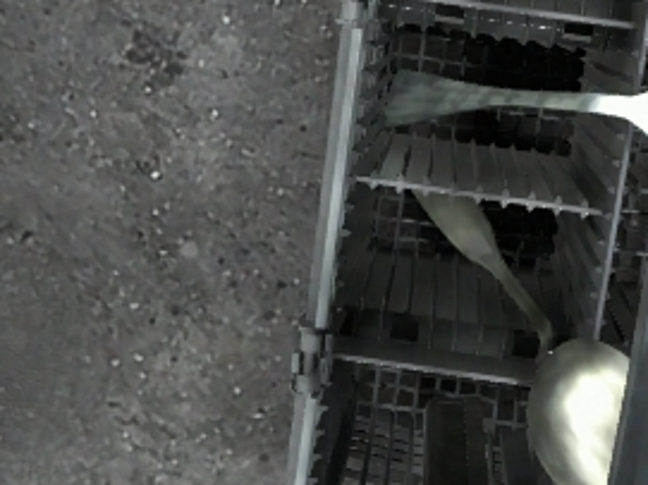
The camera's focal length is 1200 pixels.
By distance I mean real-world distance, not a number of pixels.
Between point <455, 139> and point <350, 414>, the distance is 4.2 inches.
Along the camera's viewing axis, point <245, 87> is 17.0 inches out.
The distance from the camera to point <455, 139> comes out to 16.8 inches.
